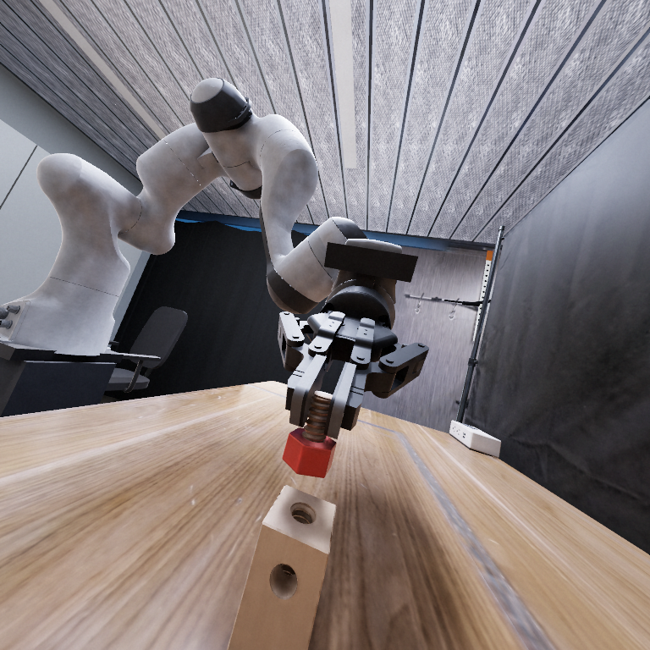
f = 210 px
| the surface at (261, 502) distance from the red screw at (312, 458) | 5.6 inches |
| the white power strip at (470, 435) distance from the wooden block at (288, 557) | 26.5 inches |
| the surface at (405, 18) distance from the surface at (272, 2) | 23.0 inches |
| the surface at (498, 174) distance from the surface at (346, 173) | 39.9 inches |
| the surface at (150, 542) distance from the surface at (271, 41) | 70.0 inches |
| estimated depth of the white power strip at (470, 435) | 22.4 inches |
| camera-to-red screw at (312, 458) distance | 3.6 inches |
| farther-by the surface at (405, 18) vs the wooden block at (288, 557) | 30.3 inches |
